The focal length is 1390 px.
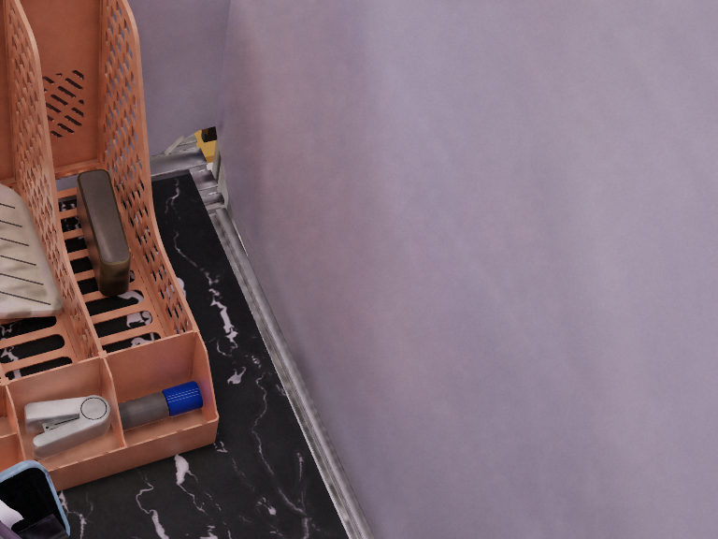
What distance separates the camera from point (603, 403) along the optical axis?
29.53 inches

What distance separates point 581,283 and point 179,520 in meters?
0.535

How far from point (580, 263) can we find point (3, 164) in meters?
0.724

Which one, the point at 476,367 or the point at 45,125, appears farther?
the point at 45,125

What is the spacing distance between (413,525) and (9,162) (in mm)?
513

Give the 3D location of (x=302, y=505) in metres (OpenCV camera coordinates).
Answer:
(-0.048, 0.200, 1.180)

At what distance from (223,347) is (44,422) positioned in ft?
0.615

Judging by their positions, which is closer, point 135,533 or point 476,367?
point 476,367

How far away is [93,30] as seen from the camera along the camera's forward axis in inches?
47.18

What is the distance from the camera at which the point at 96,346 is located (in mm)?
1135

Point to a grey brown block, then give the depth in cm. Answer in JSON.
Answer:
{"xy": [110, 228], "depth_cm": 124.1}

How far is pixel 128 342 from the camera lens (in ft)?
4.080

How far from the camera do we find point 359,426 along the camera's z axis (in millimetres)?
1168

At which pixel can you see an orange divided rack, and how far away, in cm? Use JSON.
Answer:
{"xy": [23, 25], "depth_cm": 107.3}

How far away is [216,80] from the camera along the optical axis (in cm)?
134.9

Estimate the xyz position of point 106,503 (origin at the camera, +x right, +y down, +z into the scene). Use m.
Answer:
(-0.209, 0.194, 1.152)

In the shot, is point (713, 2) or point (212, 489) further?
point (212, 489)

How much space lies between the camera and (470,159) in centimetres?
82.3

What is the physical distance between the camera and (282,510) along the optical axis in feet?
3.854
